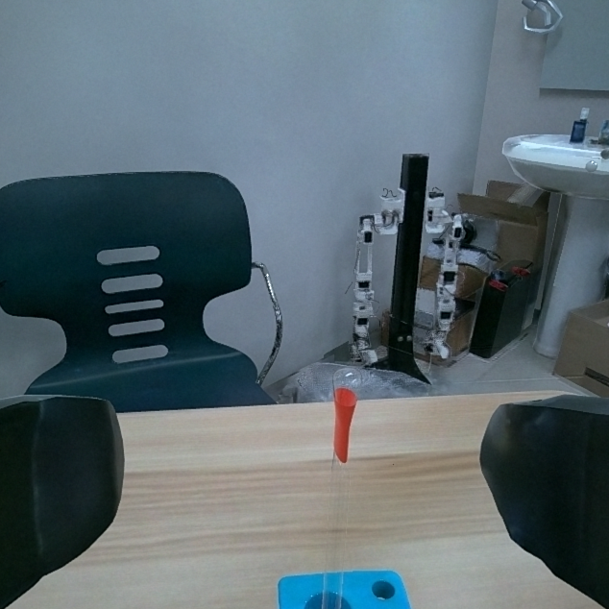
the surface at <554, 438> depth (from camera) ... 9 centimeters
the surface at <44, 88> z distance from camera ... 105 centimeters
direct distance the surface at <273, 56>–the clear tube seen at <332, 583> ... 142 centimeters
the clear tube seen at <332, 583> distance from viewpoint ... 21 centimeters
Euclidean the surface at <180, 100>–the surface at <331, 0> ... 56 centimeters
